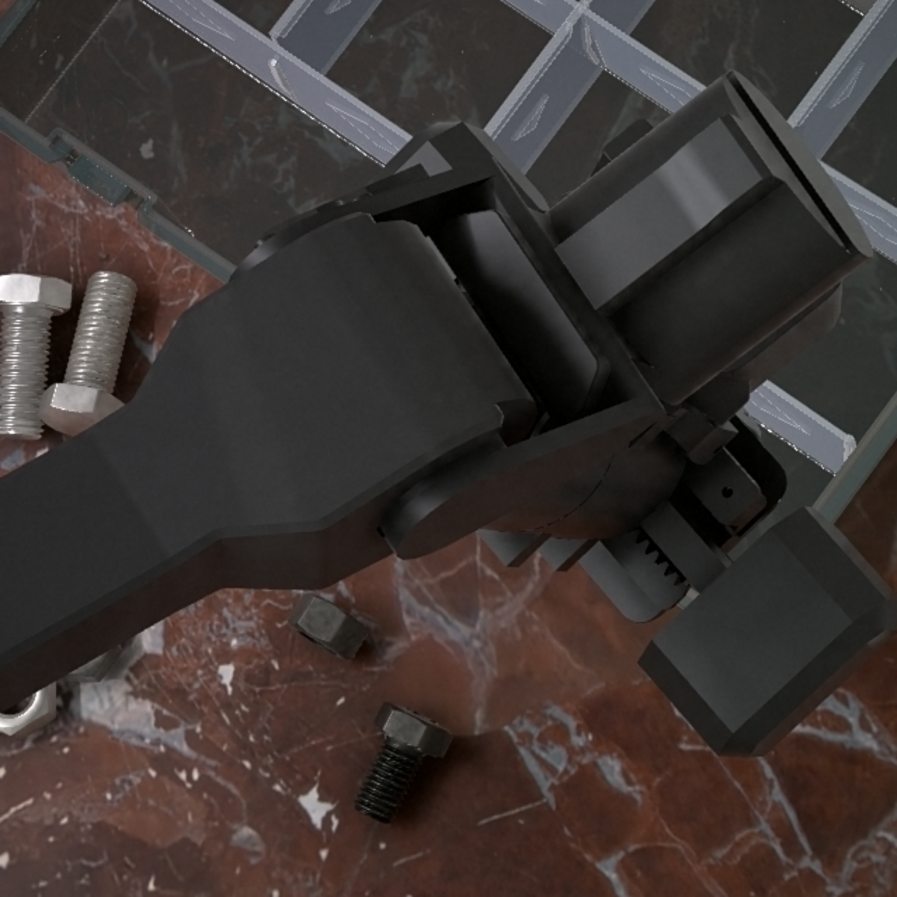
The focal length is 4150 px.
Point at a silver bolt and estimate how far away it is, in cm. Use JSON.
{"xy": [98, 329], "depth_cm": 127.1}
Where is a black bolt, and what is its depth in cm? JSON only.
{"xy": [395, 769], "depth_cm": 122.9}
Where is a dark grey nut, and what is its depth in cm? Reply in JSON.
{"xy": [312, 623], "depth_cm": 123.7}
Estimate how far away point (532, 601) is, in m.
1.253
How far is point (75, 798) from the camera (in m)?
1.255
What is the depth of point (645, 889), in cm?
122.8
